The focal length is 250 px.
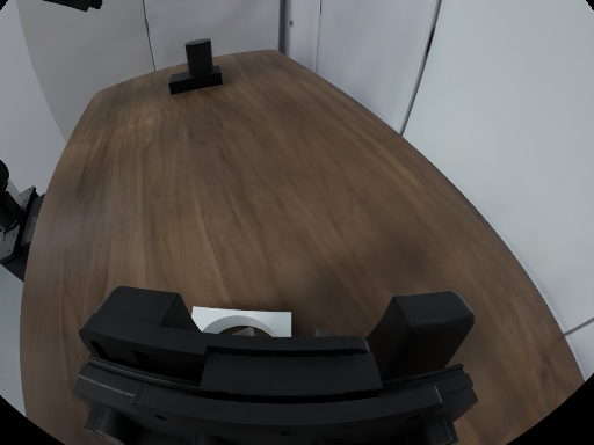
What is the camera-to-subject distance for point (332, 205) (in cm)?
26.9

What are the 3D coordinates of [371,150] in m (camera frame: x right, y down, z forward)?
(0.107, -0.104, 0.340)

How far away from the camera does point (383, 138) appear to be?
36.3 centimetres

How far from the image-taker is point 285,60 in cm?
59.8

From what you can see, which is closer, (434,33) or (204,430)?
(204,430)

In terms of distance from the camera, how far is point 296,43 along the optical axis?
0.667 metres

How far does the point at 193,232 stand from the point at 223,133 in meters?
0.179

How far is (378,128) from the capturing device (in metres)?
0.382

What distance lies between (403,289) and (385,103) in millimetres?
337

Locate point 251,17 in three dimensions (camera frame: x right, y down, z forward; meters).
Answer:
(-0.144, -0.643, 0.596)

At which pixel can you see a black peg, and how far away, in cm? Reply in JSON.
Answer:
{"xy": [203, 75], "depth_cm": 44.3}

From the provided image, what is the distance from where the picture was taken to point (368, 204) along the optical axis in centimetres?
27.3

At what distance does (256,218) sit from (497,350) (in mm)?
282

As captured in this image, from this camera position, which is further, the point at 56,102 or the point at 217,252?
the point at 56,102

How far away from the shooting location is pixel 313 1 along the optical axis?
1.606ft

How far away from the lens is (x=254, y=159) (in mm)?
311

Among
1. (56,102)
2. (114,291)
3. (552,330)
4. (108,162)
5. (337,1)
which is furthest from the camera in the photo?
(56,102)

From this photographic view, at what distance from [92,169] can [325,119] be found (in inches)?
15.20
